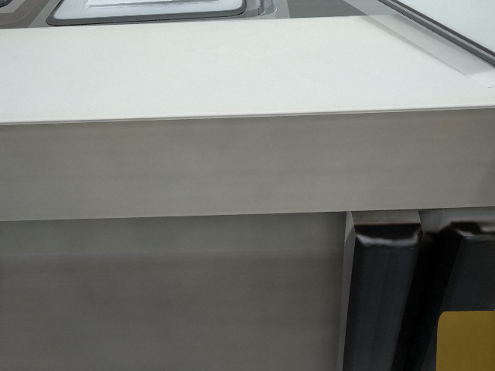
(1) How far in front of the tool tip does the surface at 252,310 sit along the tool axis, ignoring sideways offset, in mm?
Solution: 104 mm ahead.
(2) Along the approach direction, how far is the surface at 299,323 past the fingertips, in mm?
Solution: Around 109 mm to go.
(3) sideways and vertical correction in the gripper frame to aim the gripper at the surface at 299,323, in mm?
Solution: The gripper should go 28 mm to the right and 45 mm down.
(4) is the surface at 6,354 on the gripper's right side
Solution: no
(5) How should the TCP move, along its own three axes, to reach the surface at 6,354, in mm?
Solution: In the gripper's own frame, the offset from the fingertips to the surface at 6,354 is 103 mm to the left, 65 mm down and 122 mm forward.
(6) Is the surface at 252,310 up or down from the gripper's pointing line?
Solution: It's down.
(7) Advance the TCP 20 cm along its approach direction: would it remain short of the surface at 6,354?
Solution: no
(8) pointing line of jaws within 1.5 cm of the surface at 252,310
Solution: no
